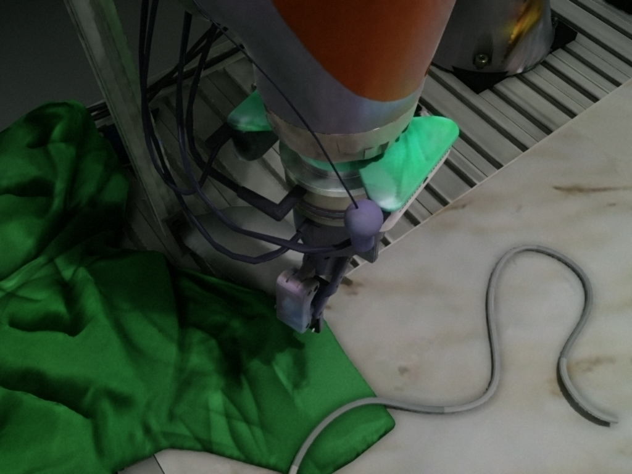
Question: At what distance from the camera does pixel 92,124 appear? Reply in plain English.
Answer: Somewhere near 76.4 centimetres.

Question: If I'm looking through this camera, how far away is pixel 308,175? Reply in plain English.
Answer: I'd estimate 42.0 centimetres.

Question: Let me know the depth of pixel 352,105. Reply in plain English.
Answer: Estimated at 33.4 centimetres.

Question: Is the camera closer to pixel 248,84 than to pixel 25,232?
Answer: No

